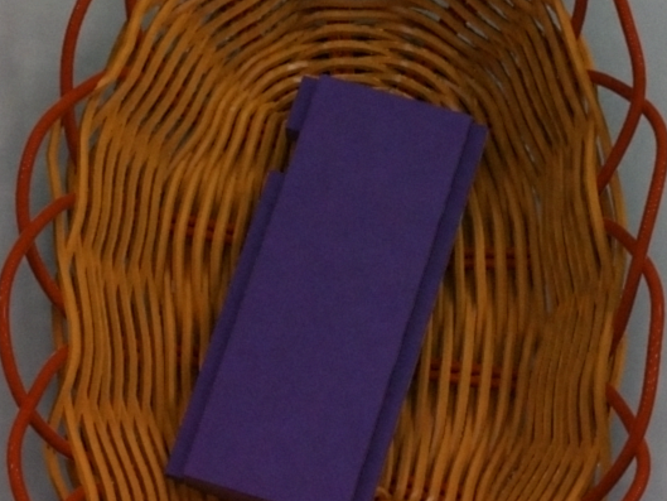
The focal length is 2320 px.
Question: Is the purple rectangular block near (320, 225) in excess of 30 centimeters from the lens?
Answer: Yes.

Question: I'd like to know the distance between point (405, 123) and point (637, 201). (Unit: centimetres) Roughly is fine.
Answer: 5 centimeters.

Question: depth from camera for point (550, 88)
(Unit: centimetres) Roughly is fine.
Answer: 46 centimeters.

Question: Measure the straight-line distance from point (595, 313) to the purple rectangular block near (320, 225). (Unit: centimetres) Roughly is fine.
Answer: 6 centimeters.

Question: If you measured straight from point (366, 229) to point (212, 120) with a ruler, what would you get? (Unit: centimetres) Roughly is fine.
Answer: 4 centimeters.

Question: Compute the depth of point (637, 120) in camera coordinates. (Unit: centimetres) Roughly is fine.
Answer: 45 centimeters.

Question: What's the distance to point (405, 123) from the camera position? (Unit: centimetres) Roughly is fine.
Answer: 47 centimeters.

